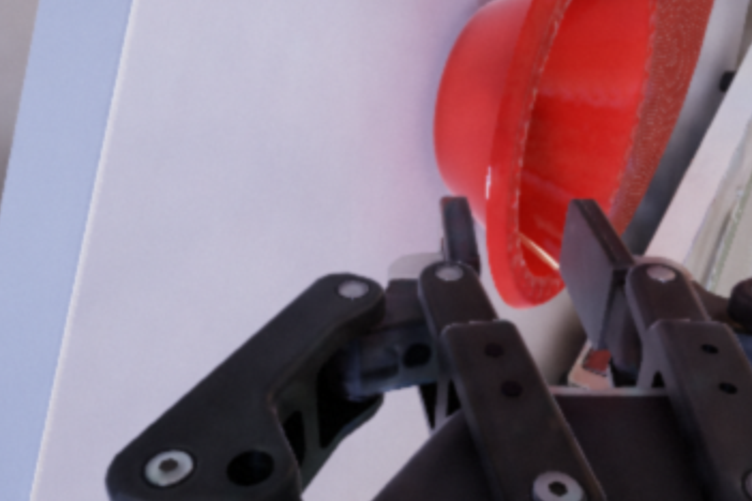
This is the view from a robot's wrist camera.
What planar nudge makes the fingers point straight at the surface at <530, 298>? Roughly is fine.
right by 2 cm, down by 6 cm
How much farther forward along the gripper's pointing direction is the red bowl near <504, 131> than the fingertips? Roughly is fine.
approx. 3 cm
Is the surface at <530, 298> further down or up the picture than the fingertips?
down
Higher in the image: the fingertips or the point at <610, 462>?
the fingertips
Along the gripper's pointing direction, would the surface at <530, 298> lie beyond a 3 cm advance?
yes
